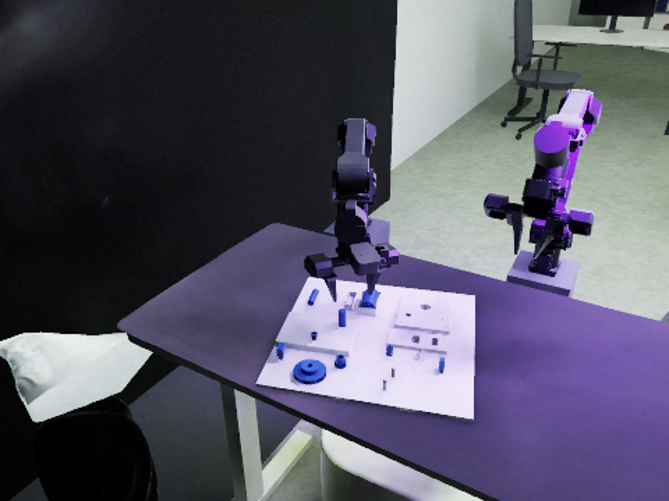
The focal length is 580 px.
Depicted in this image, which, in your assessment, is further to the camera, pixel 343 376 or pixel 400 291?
pixel 400 291

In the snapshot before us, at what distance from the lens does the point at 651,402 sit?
1.023 metres

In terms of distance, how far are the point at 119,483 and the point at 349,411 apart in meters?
0.825

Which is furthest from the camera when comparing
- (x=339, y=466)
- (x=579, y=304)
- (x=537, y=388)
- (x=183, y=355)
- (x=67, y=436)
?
(x=339, y=466)

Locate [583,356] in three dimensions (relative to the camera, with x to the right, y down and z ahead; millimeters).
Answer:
(472, 203, 1130)

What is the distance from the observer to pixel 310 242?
60.87 inches

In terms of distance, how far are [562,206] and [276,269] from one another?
0.675m

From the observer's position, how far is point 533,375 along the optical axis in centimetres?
108.5

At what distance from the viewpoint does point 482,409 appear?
3.299 feet

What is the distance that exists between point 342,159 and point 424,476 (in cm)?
93.4

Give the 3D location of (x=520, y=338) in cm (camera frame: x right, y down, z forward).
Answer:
(37.0, 17.7, 117.9)

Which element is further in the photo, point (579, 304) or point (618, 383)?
point (579, 304)

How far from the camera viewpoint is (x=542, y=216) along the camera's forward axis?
1.078 m

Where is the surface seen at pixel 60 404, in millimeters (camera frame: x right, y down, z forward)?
(-637, 359, 1310)

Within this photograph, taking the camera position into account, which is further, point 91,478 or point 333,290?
point 91,478

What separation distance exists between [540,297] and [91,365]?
1.080m

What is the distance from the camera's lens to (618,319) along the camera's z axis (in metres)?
1.238

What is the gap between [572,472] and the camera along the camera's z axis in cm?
89.2

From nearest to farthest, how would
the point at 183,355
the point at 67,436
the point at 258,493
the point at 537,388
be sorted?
the point at 537,388, the point at 183,355, the point at 67,436, the point at 258,493

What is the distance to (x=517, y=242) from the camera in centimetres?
107.1

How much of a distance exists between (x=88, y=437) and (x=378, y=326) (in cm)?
80.3

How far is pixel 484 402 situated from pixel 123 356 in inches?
35.31

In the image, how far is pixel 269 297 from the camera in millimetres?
1315
